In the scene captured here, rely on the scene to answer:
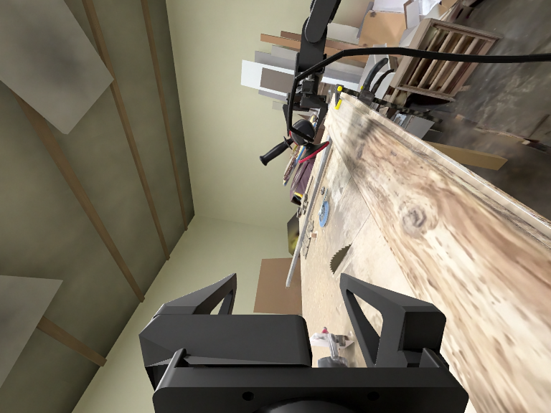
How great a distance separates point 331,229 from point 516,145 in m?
1.098

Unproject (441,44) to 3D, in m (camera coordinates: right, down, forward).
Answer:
(1.051, -1.028, 1.195)

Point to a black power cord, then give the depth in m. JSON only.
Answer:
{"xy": [447, 55], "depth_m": 0.221}

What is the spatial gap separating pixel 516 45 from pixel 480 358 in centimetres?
170.6

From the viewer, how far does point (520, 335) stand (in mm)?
155

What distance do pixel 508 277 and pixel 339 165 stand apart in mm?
579

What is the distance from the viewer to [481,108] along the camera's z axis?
113.8cm

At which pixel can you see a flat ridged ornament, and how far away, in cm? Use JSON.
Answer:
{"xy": [305, 244], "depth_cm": 101.3}

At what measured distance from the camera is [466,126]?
1.207m

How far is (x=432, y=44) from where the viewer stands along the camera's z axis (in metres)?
1.157

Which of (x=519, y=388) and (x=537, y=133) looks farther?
(x=537, y=133)

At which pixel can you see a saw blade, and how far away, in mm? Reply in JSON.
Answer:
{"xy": [337, 257], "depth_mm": 545}

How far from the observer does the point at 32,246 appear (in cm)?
127.4

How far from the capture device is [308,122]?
39.6cm

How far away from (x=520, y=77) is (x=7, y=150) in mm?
2809

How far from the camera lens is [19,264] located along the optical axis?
3.997 feet

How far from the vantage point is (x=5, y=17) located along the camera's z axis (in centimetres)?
94.0

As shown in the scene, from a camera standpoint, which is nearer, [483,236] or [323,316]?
[483,236]

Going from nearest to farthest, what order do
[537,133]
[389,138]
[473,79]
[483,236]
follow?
[483,236] < [389,138] < [537,133] < [473,79]

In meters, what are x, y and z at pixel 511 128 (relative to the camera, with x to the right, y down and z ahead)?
(1.213, -0.400, 0.970)
